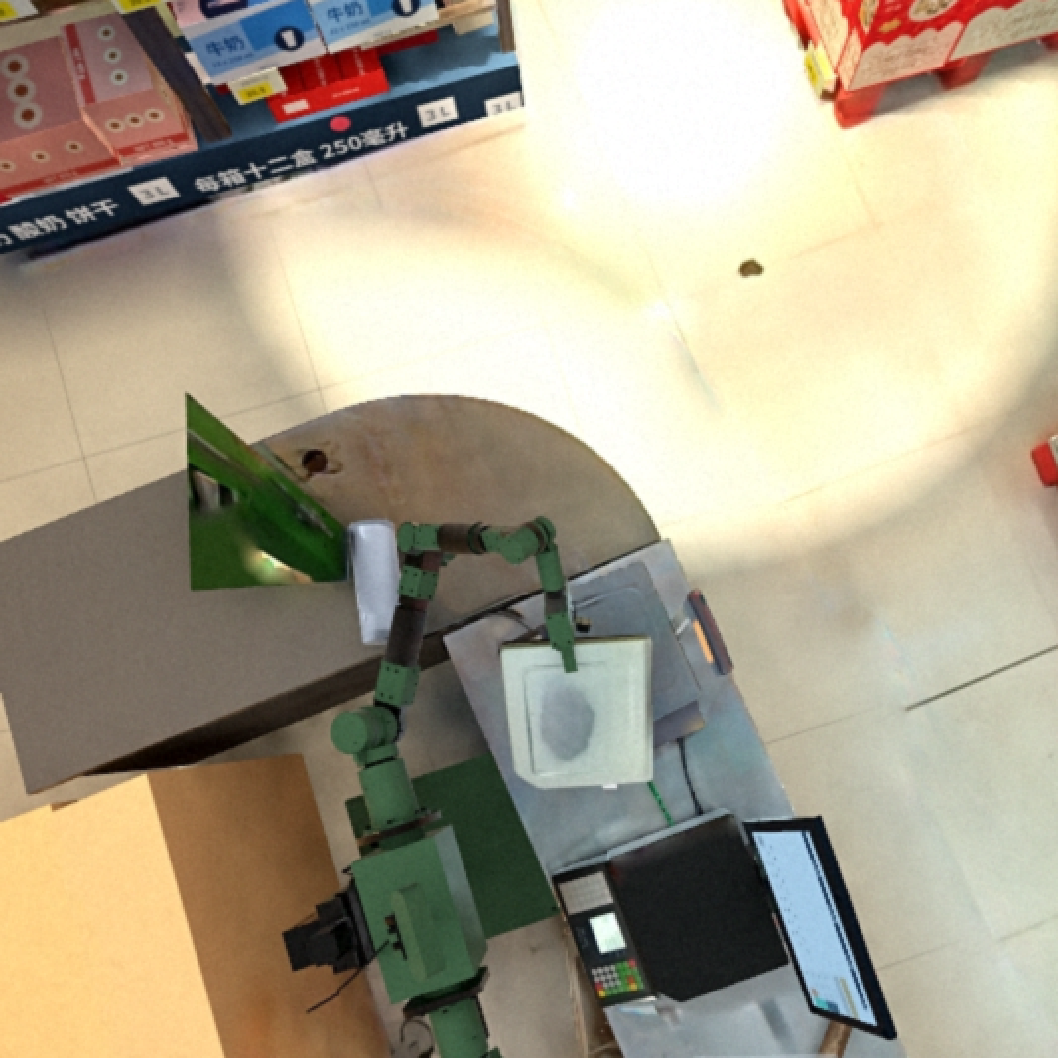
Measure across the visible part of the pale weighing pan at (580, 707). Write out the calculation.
Actual span ≈ 29.1 cm
Edges: (508, 715), (652, 709)
Apparent span = √((652 − 508)² + (715 − 709)²) = 144 px
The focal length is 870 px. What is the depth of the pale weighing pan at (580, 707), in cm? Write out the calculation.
Depth = focal length × actual span ÷ apparent span = 870 × 29.1 ÷ 144 = 175.8 cm
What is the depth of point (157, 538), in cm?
208.0
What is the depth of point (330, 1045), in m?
2.353
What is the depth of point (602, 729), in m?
1.778
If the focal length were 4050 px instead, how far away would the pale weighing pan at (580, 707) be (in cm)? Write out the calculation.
Depth = focal length × actual span ÷ apparent span = 4050 × 29.1 ÷ 144 = 818.4 cm
